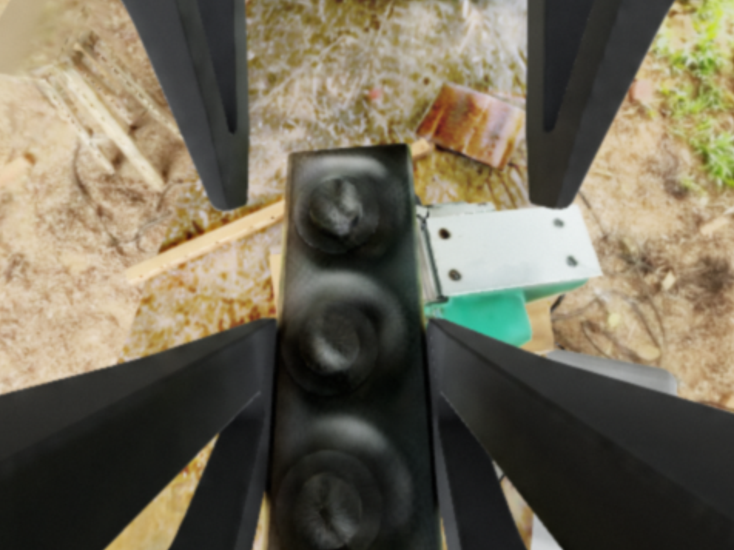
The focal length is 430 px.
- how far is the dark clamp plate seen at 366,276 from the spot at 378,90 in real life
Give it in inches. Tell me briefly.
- About 24 inches.
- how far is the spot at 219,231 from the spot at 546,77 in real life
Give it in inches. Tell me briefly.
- About 20 inches.
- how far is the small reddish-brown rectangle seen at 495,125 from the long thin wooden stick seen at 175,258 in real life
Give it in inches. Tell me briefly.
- About 18 inches.
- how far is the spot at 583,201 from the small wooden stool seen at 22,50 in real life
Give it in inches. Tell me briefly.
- About 65 inches.
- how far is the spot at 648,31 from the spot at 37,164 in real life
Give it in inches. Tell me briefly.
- About 74 inches.
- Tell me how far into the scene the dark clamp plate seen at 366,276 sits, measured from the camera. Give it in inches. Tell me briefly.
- 3 inches from the camera.
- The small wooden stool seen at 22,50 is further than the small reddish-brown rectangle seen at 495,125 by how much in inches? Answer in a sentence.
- The small wooden stool seen at 22,50 sits 18 inches further back.
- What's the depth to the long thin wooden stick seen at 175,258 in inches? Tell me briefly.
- 21 inches.
